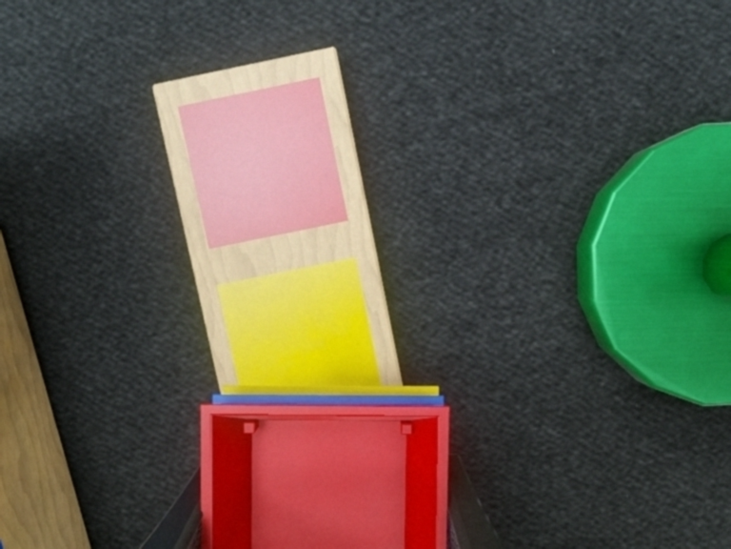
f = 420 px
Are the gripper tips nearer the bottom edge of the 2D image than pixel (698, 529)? No.
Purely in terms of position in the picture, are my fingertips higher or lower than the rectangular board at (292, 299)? The fingertips are lower in the picture.
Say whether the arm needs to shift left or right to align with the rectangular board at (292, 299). Confirmed: left.
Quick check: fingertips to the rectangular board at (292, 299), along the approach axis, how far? Around 5.7 centimetres forward.
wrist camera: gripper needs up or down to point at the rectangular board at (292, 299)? Nudge it up.
